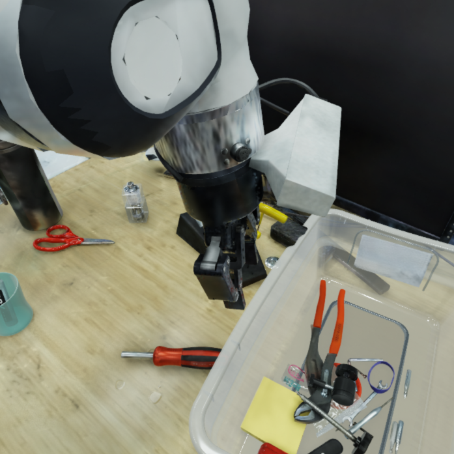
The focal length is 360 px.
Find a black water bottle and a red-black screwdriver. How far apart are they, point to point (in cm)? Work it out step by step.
Black water bottle: pixel (31, 211), depth ≈ 72.3 cm
Red-black screwdriver: pixel (177, 355), depth ≈ 52.4 cm
Gap across the image ≈ 39.4 cm
Depth gap = 72.3 - 52.4 = 19.9 cm
Straight-line distance = √(gap across the image² + depth gap²) = √(39.4² + 19.9²) = 44.1 cm
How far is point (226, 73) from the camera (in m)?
0.229
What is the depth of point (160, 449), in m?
0.462
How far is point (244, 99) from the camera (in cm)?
24.5
